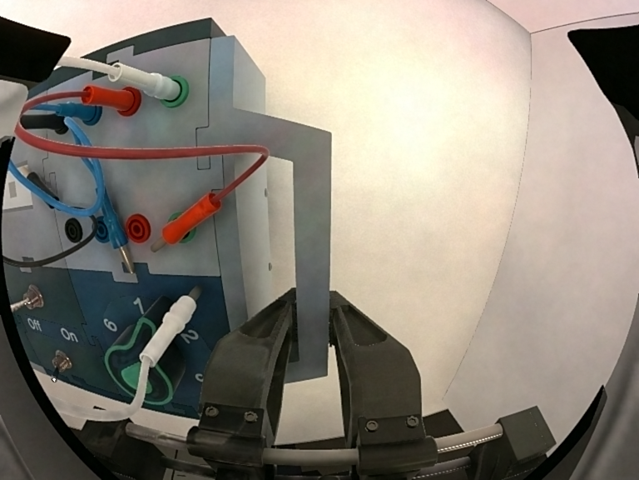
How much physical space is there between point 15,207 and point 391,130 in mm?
323

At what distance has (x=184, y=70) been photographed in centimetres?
9.0

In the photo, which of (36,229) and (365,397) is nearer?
(365,397)

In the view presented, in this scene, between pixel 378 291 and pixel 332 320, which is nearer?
pixel 332 320

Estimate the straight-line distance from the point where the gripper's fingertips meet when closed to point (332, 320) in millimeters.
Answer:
27

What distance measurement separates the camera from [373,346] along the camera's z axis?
0.292ft

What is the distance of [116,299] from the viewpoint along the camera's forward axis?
0.398 ft

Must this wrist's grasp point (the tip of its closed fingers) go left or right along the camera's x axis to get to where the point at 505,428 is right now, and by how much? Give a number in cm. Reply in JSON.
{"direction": "right", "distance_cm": 5.9}

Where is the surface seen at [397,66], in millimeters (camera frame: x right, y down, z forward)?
(80, -178, 246)

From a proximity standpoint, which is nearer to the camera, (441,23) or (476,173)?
(441,23)

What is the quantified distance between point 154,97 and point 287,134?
0.059 m

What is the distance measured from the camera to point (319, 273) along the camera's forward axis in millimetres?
118

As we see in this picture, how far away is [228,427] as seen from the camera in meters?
0.064

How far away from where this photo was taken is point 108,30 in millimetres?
162

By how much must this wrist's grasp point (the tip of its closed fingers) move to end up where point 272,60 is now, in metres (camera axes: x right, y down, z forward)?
(-0.039, -0.192, 0.067)

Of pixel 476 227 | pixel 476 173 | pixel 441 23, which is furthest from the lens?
pixel 476 227

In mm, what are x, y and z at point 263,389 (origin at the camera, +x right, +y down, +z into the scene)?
(-17, 44, 75)

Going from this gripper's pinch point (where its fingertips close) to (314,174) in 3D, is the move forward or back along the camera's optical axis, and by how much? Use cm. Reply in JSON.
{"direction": "back", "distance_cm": 4.6}

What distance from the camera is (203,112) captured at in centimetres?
9.6

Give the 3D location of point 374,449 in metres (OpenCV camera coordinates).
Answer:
(0.015, 0.056, 0.060)

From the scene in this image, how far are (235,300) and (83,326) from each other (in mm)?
112

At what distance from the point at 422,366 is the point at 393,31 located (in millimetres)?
451

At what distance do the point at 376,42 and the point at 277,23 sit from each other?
9.9cm

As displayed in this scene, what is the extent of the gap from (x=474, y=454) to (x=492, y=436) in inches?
0.87

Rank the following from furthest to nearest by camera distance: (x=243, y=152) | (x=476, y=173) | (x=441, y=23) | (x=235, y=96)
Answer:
(x=476, y=173)
(x=441, y=23)
(x=235, y=96)
(x=243, y=152)

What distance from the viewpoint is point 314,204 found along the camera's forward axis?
10.8 cm

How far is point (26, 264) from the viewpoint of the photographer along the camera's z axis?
64mm
